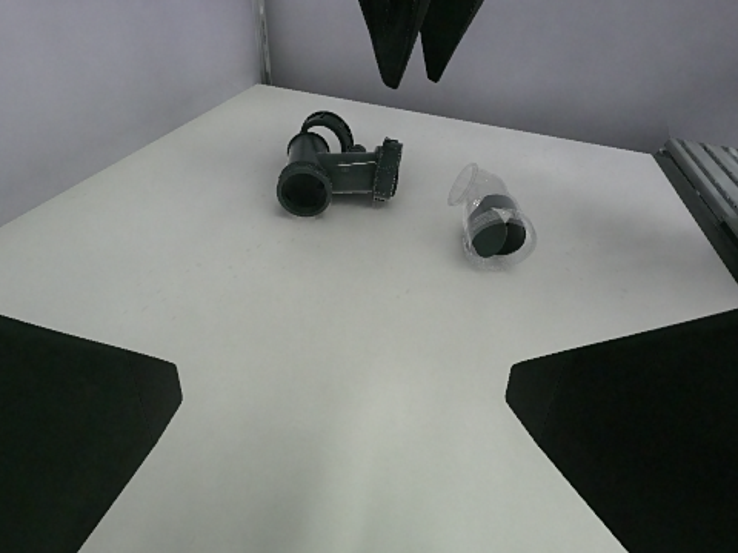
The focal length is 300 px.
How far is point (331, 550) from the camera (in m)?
0.155
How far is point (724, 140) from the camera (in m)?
0.466
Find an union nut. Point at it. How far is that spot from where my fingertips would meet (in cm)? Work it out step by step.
Where the fingertips would meet: at (343, 345), depth ~ 7.6 cm
Union nut: at (392, 152), depth ~ 31.2 cm
Ahead = object depth - fingertip depth = 31.2 - 7.6 = 23.6 cm
Right of the fingertips ~ 6.1 cm
Down from the fingertips ~ -14.5 cm
Distance = sqrt(ahead**2 + right**2 + down**2) = sqrt(23.6**2 + 6.1**2 + (-14.5)**2) = 28.4 cm
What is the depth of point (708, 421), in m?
0.038
